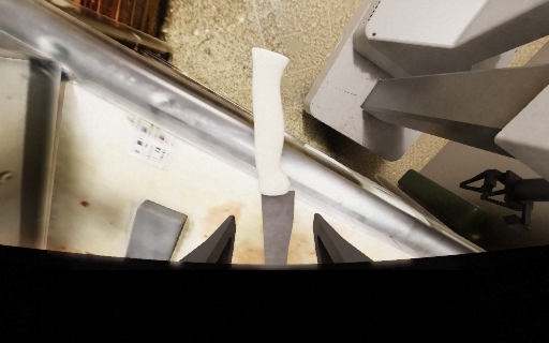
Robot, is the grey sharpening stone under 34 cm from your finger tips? Yep
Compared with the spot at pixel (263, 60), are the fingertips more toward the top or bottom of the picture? Bottom
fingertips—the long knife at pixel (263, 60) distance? About 11.9 cm
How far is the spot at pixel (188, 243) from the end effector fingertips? About 15.7 cm
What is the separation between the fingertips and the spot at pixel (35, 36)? About 26.1 cm
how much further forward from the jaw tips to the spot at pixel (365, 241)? About 5.5 cm
